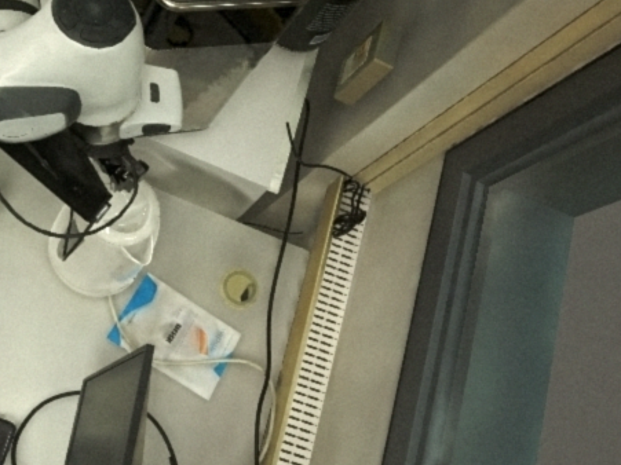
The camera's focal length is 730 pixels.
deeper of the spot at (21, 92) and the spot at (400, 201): the spot at (400, 201)
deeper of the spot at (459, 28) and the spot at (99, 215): the spot at (459, 28)
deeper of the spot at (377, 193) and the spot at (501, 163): the spot at (377, 193)
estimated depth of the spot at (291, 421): 1.093 m
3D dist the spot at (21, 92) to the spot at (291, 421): 0.676 m
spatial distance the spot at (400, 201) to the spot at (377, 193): 0.092 m
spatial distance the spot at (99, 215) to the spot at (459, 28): 0.519 m
